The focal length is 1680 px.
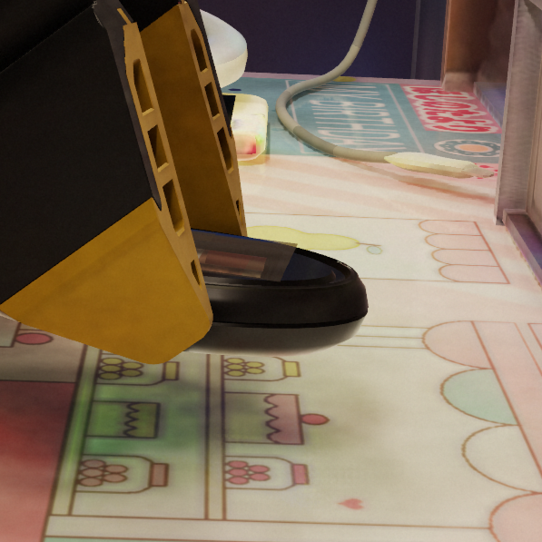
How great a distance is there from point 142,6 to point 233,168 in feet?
0.14

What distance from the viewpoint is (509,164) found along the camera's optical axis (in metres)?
0.53

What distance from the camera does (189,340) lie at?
326mm

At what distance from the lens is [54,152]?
0.30 metres

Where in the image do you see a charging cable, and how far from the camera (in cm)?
[413,159], 57.8 cm

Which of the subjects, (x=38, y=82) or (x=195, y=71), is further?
(x=195, y=71)

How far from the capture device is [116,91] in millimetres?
295

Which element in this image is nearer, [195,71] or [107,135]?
[107,135]

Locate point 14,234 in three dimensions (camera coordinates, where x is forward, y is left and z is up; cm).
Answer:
(30.3, 4.6, 0.7)

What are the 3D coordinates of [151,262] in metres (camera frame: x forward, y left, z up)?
(0.306, 0.022, 0.001)

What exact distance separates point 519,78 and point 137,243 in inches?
9.81

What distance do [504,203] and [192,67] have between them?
0.19 metres

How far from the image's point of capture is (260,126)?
23.98 inches

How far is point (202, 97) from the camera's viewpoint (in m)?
0.37

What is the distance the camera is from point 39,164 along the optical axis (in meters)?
0.30

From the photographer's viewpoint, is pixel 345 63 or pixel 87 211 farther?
pixel 345 63

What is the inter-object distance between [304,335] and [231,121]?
0.29 metres

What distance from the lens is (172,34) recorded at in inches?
14.50
